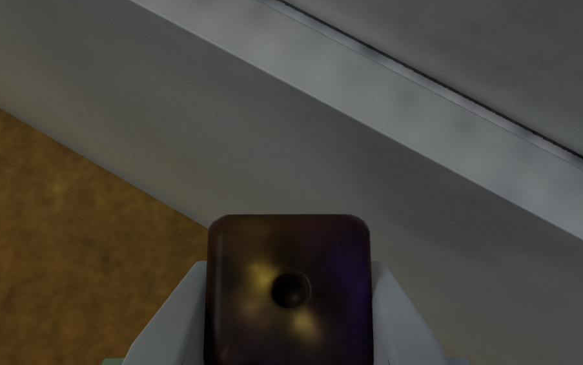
Distance of the dark brown block near (301,274) from the lens in centimeters? Number only.
16.6
Which is closer: point (169,362), point (100,48)?
point (169,362)
In this image, is point (177,144) over 80 centimeters away from the camera? Answer yes or no.
no
How far from the camera would you say point (176,240) is in centimeters? Number only.
44.2
Give me the depth of point (164,45). Use centimeters. Number only.
23.4
the camera and point (435,267) more than 60 centimeters apart? Answer yes or no.
no
How much distance separates the camera from point (250,201) in centimeters? Number only.
34.0
